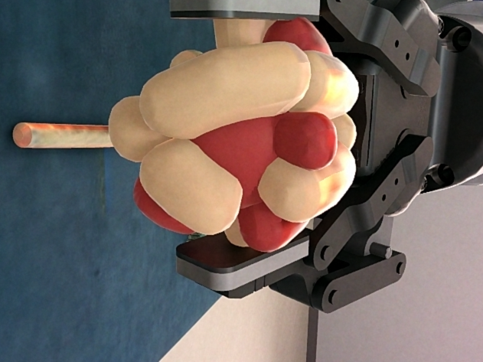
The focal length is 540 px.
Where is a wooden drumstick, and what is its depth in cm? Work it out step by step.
Position in the image: (73, 134)
Endpoints: (63, 124), (63, 147)
Span in pixels = 147 − 124 = 23 px
Actual span ≈ 1.5 cm
Distance = focal length × actual span / span in pixels = 540 × 1.5 / 23 = 35.2 cm
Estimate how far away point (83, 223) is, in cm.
38.4
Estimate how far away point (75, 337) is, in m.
0.39
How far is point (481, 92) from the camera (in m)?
0.20
